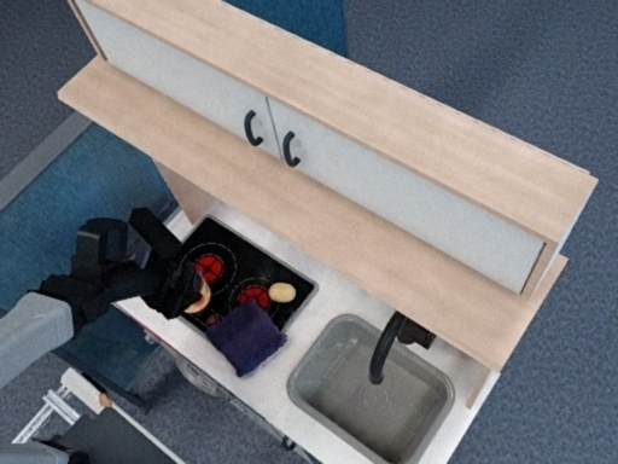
need distance the egg-shaped toy at 285,294 to the spot at 73,319
I need it in centimetres.
approximately 36.9 centimetres
please estimate depth for the purple cloth at 256,330
I need it in centimetres.
approximately 103.9 centimetres
nearer the camera? the spot at 390,267 or the egg-shaped toy at 285,294
the spot at 390,267
Along the viewing direction, how far away is the spot at 277,224 (centimetres)?
approximately 65.6 centimetres
Camera distance of the spot at 517,90 (centimetres)?
approximately 200.7 centimetres
How far is the spot at 152,422 from me, looking through this camera (centimetres)?
approximately 162.7 centimetres
What depth would a depth sensor at the camera report for the spot at 73,319 (centimetres)?
approximately 77.8 centimetres
